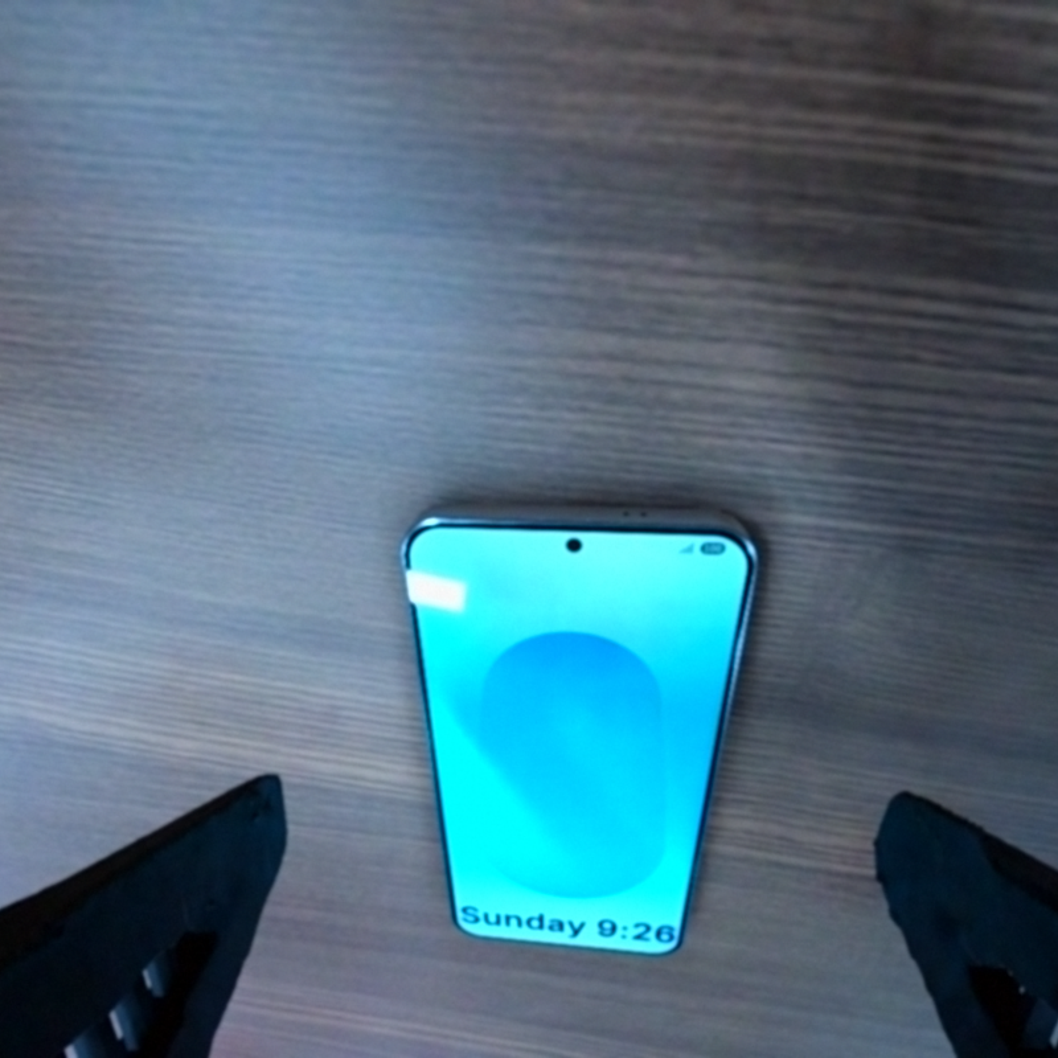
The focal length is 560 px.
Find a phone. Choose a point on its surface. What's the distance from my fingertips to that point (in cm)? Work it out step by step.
Where the fingertips would meet: pixel (574, 810), depth ≈ 9.1 cm
Phone: pixel (627, 657), depth ≈ 11.9 cm
Ahead = object depth - fingertip depth = 11.9 - 9.1 = 2.8 cm
Right of the fingertips ≈ 1.4 cm
Down from the fingertips ≈ -1.9 cm
Total distance = √(ahead² + right² + down²) = √(2.8² + 1.4² + (-1.9)²) = 3.7 cm
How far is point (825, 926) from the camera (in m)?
0.173
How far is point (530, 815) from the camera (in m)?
0.145
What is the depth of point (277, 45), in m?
0.083
